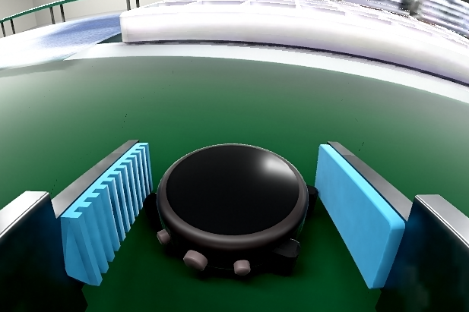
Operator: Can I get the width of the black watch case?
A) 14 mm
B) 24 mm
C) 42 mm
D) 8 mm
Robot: C) 42 mm
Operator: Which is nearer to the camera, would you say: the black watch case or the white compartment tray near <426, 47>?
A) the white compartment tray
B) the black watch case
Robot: B) the black watch case
